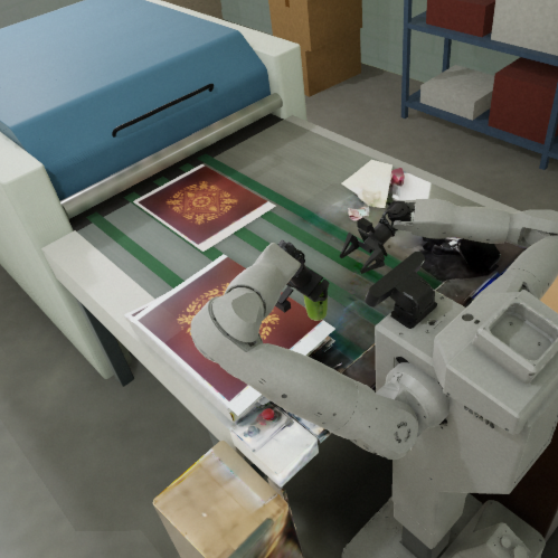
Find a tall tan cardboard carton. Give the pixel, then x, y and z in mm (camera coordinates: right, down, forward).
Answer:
(232, 550), at (-121, 702, 1514)

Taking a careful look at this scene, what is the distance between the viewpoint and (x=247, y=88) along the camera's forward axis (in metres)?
2.860

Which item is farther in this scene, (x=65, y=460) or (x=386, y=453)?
(x=65, y=460)

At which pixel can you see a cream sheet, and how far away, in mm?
[378,177], 2498 mm

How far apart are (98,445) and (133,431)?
16.4cm

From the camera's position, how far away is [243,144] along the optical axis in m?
2.865

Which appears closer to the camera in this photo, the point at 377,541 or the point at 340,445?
the point at 377,541

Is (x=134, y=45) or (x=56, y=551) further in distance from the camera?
(x=134, y=45)

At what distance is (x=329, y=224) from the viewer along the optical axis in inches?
91.68

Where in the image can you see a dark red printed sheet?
(226, 202)

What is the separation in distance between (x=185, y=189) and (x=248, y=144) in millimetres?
441

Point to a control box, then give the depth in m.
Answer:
(287,443), 1.621 m

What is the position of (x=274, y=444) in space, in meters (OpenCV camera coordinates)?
(-0.012, 0.460, 1.624)

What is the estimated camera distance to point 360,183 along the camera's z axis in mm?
2486

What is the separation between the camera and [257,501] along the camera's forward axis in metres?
1.601

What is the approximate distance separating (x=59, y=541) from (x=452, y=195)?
214.7 cm

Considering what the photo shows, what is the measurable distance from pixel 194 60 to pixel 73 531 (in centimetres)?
214.1

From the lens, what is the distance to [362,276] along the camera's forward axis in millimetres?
2085

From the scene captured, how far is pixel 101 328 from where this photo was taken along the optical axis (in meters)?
2.694

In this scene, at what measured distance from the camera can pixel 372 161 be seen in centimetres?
259.7

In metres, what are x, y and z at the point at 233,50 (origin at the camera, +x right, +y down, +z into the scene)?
(-0.223, -1.113, 2.845)
